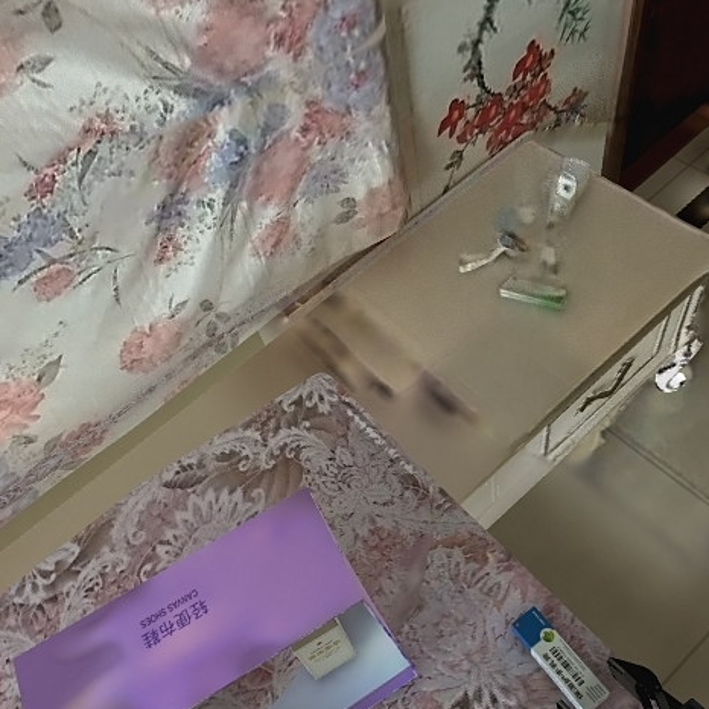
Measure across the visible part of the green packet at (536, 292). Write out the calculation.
Physical span ~ 11.3 cm
Opposite edges: (502, 285), (565, 299)
Apparent span = sqrt((565 - 502)**2 + (299 - 285)**2) = 65 px
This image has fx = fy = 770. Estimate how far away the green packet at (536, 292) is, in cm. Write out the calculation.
Distance from the camera = focal length * physical span / apparent span = 770 * 11.3 / 65 = 133.9 cm
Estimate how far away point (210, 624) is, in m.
0.645
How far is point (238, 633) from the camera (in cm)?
63.5
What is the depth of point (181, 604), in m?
0.662
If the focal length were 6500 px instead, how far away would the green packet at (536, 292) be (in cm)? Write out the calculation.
Distance from the camera = focal length * physical span / apparent span = 6500 * 11.3 / 65 = 1130.0 cm
